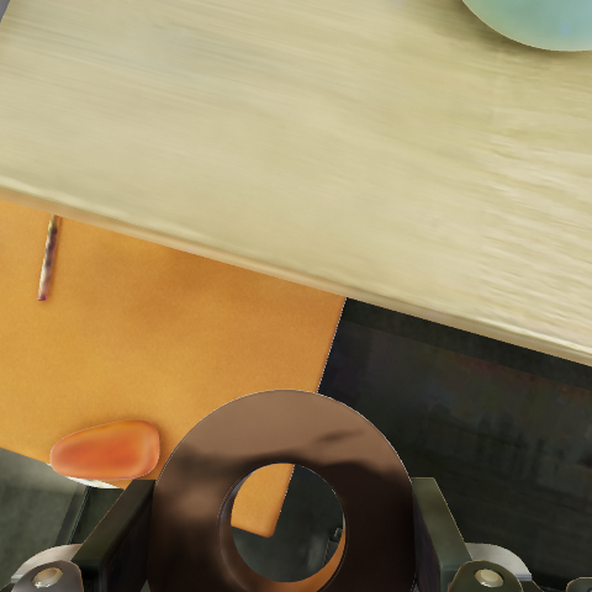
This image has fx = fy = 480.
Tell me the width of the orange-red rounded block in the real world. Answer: 4.5 centimetres
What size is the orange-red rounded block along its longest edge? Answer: 8.8 centimetres
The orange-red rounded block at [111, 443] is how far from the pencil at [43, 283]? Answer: 16.6 centimetres
